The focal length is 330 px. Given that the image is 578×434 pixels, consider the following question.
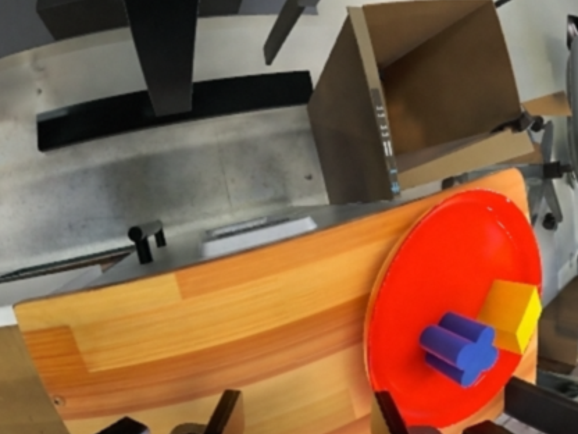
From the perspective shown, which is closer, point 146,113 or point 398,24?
point 398,24

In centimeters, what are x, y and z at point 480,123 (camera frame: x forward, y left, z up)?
(55.2, -37.9, 17.9)

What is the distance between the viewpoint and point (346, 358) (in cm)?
19.2

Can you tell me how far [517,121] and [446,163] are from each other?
0.168 meters

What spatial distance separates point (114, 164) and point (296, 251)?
2.073 feet

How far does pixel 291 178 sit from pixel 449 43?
48.7cm

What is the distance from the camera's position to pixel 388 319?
197 millimetres

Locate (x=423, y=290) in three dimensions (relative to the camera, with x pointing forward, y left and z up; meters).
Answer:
(0.204, -0.089, -0.051)

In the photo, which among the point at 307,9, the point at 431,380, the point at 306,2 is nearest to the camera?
the point at 306,2

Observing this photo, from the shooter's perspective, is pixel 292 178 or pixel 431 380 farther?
pixel 292 178

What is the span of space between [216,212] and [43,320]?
0.593 meters

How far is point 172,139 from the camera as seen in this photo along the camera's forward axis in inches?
27.37

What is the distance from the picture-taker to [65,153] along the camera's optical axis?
620 millimetres

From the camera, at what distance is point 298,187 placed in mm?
785

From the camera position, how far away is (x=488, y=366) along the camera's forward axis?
174 mm

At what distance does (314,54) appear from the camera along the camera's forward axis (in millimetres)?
789

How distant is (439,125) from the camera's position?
666 mm
